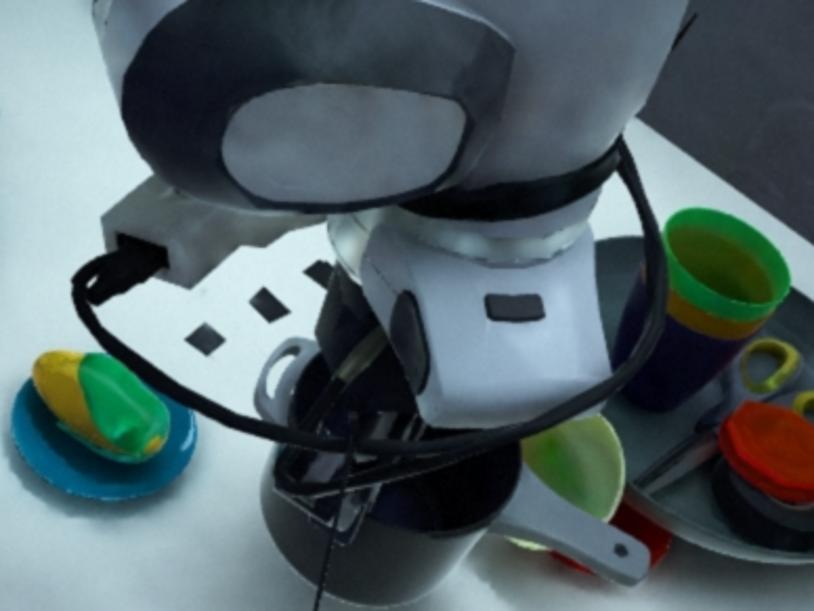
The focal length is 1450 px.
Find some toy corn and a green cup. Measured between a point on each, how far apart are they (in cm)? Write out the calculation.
Toy corn: pixel (114, 393), depth ~ 74.5 cm
Green cup: pixel (705, 246), depth ~ 85.6 cm
Difference in the image plane ~ 34.2 cm
Depth difference = 85.6 - 74.5 = 11.1 cm
Straight-line distance = sqrt(difference in the image plane**2 + depth difference**2) = sqrt(34.2**2 + 11.1**2) = 36.0 cm
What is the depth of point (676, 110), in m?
1.601
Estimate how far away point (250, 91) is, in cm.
38.2
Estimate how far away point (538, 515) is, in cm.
67.3
